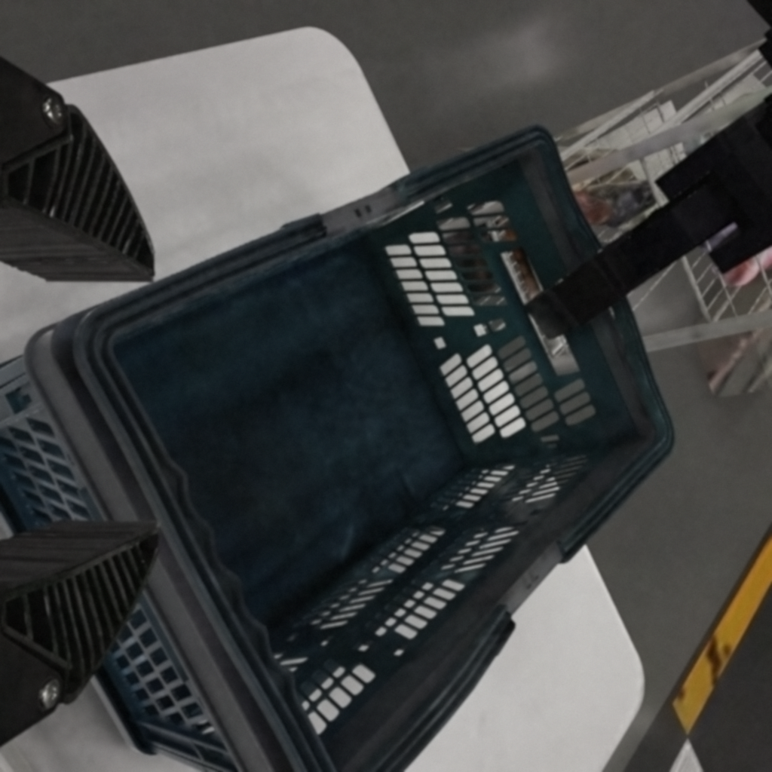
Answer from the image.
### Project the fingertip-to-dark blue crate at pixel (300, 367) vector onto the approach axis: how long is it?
Still 306 mm.

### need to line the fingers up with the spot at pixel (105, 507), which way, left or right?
Should be left.

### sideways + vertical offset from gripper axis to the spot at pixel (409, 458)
37 mm to the right and 37 mm down should do it.

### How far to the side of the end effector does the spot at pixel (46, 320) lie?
Best guess: 135 mm to the left.

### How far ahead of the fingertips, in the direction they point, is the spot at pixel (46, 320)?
Approx. 200 mm.

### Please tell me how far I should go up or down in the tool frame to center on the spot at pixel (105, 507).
The up/down move of the end effector in its own frame that lines it up with the spot at pixel (105, 507) is 37 mm down.

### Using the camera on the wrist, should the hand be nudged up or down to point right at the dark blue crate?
Nudge it up.

